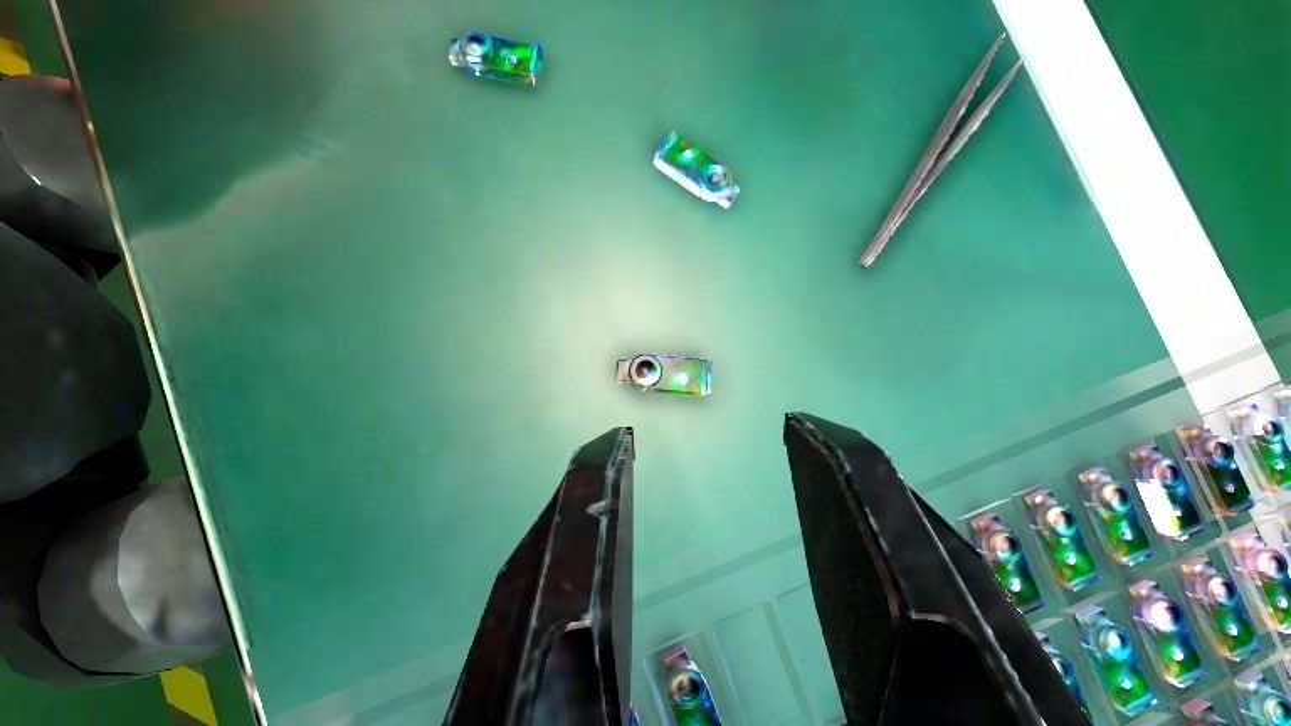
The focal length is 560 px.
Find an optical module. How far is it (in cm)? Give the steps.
Position in the image: (484, 51)
Edges: (450, 47), (540, 67)
Apparent size = √((540 − 450)² + (67 − 47)²) = 92 px
True size ≈ 3.4 cm
Depth = focal length × true size / apparent size = 560 × 3.4 / 92 = 20.7 cm
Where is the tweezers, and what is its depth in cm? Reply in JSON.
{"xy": [918, 184], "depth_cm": 21.4}
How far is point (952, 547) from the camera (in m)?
0.067
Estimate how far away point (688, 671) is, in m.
0.176
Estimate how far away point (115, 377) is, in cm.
27.8
